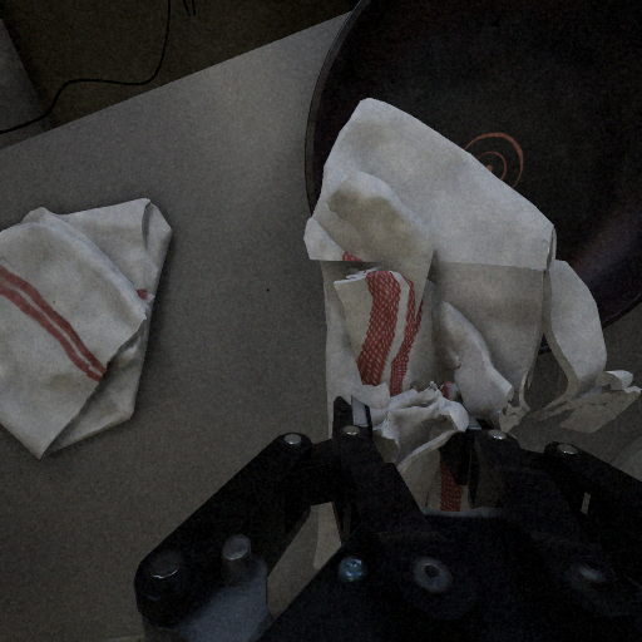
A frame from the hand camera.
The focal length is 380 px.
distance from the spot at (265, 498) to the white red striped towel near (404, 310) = 79 mm.
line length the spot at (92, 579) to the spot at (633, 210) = 685 mm.
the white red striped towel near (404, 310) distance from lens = 137 mm.
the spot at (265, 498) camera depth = 89 mm.
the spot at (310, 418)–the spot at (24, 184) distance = 346 mm.
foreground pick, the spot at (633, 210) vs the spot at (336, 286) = The spot at (336, 286).
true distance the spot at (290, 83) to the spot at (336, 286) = 269 mm.
